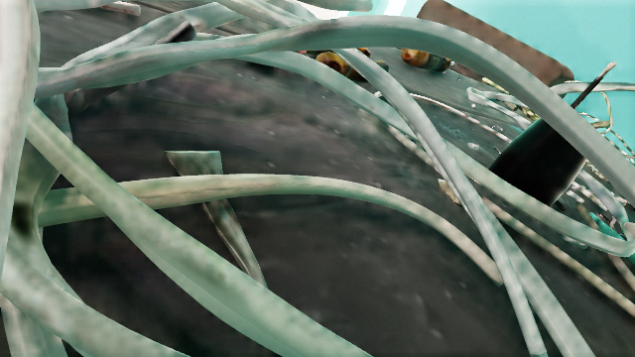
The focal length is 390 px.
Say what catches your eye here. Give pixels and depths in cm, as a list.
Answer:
- long white cable (280, 40): 9.3 cm

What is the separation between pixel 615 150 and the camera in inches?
3.55

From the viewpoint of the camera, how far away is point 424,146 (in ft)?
0.53

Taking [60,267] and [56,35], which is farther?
[56,35]

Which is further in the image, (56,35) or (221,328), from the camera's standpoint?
(56,35)

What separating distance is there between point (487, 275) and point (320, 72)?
0.355ft

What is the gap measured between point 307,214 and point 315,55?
19.6 centimetres

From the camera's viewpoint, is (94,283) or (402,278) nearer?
(94,283)

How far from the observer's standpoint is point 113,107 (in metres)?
0.12

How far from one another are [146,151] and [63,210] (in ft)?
0.15

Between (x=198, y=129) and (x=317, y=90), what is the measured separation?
0.10 m

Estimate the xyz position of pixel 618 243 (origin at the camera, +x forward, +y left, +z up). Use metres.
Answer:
(0.188, -0.147, -0.032)

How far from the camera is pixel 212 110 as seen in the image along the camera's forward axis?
5.66 inches

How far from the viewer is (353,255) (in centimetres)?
11.2

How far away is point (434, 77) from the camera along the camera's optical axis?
18.20 inches

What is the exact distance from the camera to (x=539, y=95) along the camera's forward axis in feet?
0.30

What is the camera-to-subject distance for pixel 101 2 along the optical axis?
0.367 feet

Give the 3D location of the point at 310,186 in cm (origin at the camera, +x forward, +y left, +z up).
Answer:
(11.2, 0.2, -0.2)
